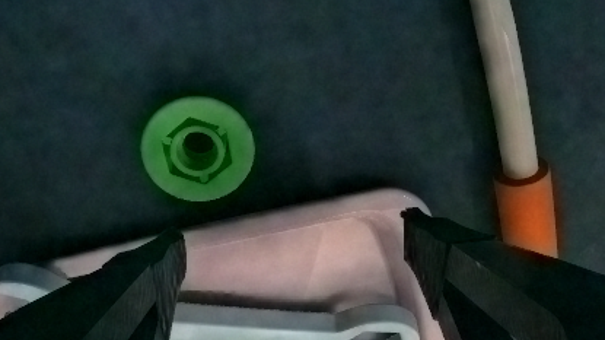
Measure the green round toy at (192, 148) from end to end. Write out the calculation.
True size ~ 3.5 cm
Edge pixels: (139, 148), (255, 148)
Size in pixels = 255 - 139 = 116 px
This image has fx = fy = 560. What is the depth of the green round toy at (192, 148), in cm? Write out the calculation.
Distance = focal length * true size / size in pixels = 560 * 3.5 / 116 = 16.9 cm
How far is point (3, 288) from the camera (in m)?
0.17
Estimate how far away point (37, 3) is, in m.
0.15
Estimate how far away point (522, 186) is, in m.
0.17
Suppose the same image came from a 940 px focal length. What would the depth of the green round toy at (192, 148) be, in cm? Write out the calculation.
Distance = focal length * true size / size in pixels = 940 * 3.5 / 116 = 28.4 cm
